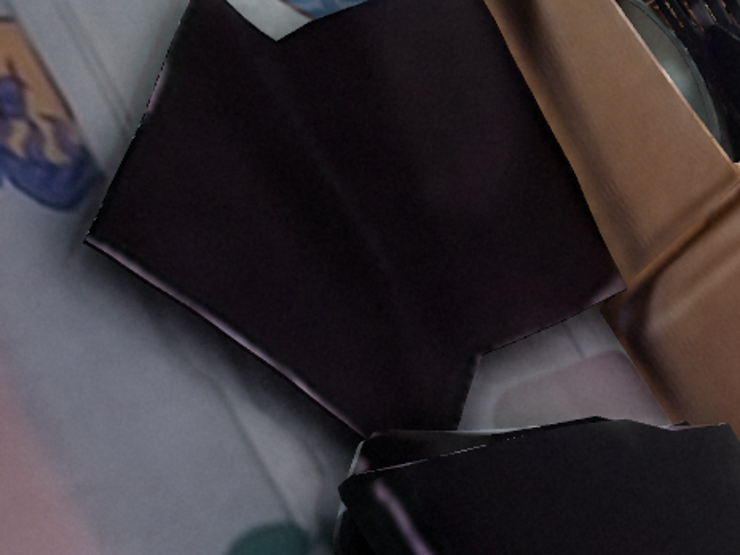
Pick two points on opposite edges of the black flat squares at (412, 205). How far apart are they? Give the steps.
Actual size ~ 12.0 cm
Edge pixels: (174, 36), (569, 317)
Size in the image = sqrt((569 - 174)**2 + (317 - 36)**2) = 485 px
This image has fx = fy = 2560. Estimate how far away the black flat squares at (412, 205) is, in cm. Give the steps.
Depth = focal length * actual size / size in the image = 2560 * 12.0 / 485 = 63.3 cm
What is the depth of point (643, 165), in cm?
65.9
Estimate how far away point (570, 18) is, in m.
0.668
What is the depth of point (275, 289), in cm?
57.3
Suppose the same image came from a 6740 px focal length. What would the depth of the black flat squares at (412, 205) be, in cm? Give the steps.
Depth = focal length * actual size / size in the image = 6740 * 12.0 / 485 = 166.8 cm
